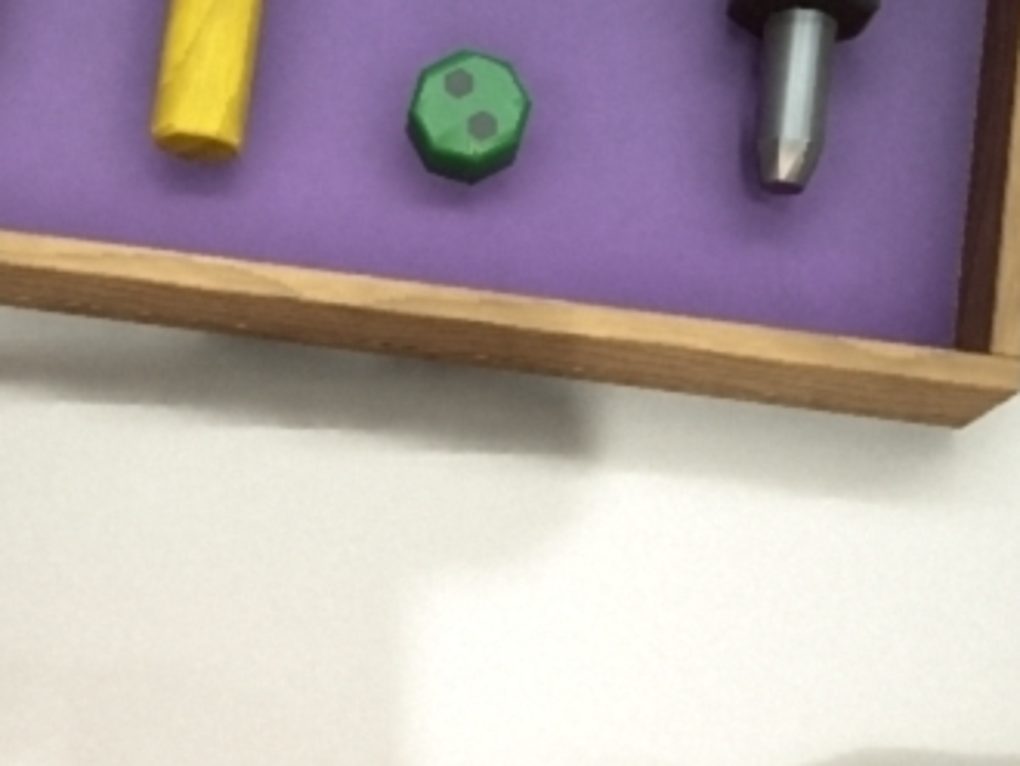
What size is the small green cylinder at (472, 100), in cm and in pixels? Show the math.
True size ≈ 1.5 cm
Opposite edges: (449, 178), (486, 55)
Size in pixels = √((486 − 449)² + (178 − 55)²) = 128 px
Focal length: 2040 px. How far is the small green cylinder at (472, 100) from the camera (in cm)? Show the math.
Depth = focal length × true size / size in pixels = 2040 × 1.5 / 128 = 23.9 cm
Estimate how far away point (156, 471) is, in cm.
25.7
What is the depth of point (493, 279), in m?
0.25
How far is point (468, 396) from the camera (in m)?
0.26
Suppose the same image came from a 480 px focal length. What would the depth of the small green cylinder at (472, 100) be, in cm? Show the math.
Depth = focal length × true size / size in pixels = 480 × 1.5 / 128 = 5.6 cm
